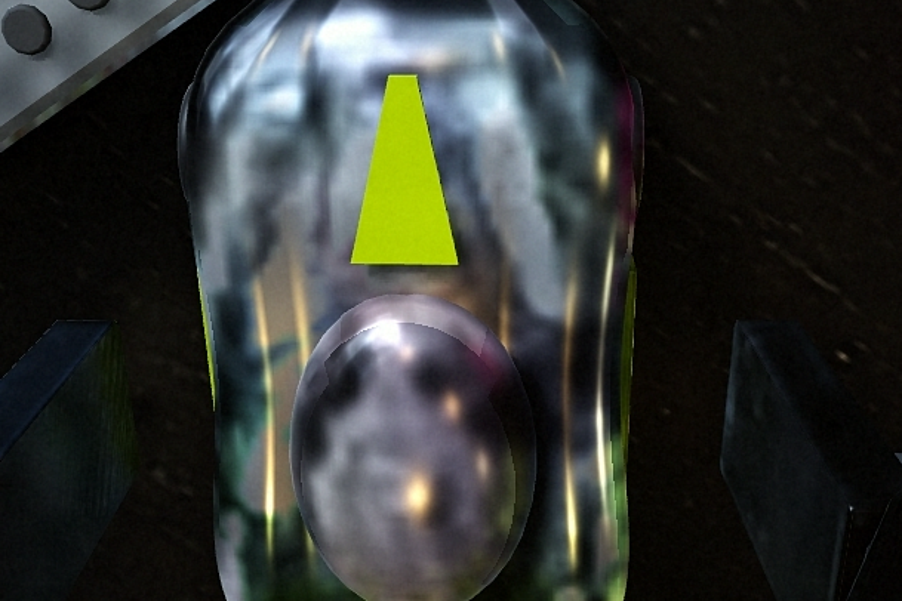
Lining up with point (x=139, y=542) — what's the left/right and up/down move for the gripper in inches?
left by 1.8, down by 1.5

Operator check: point (x=757, y=3) left or right of TCP?
right

How do I reposition the tool tip sideways and up or down so it's aimed at point (x=54, y=163) in inches?
left by 2.0, up by 0.9

How far is it, along the gripper's heading, from the fingertips to point (x=757, y=3) in inches? Just the number.
0.2

How far is point (x=139, y=542) in front of your fingers, counting only the gripper's forward direction in inches? Just the number.
0.5

How far should the fingers shift up or down, in the wrist frame, to be in line with point (x=757, y=3) in inches?
up by 1.8

